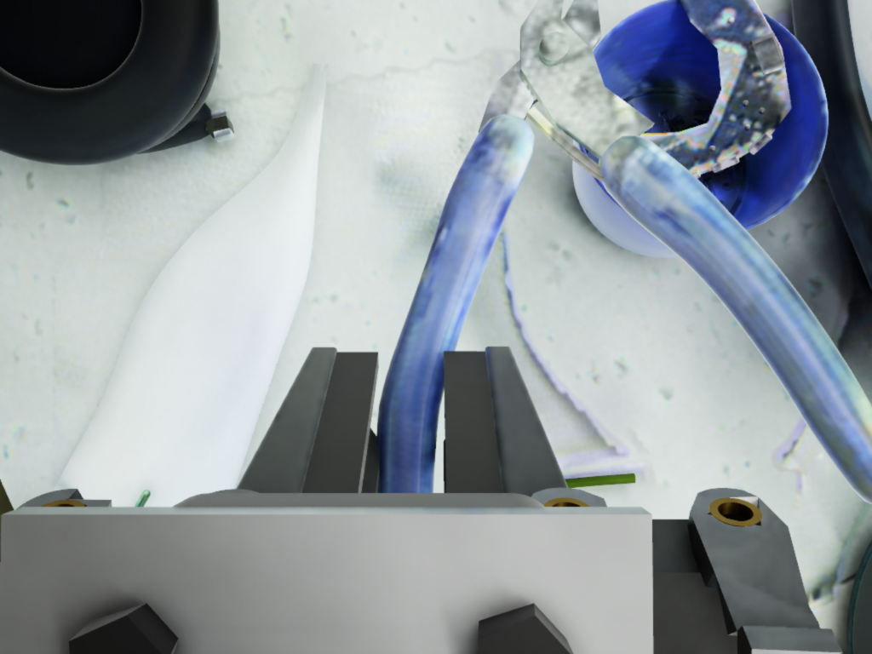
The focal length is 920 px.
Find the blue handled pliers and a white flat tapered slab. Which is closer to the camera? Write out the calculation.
Blue handled pliers: at (599, 117), depth ≈ 17.9 cm
White flat tapered slab: at (211, 320), depth ≈ 28.2 cm
Comparison: 17.9 < 28.2
Closer: blue handled pliers
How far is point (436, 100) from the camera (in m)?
0.297
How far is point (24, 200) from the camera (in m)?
0.298
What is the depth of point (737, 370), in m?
0.282
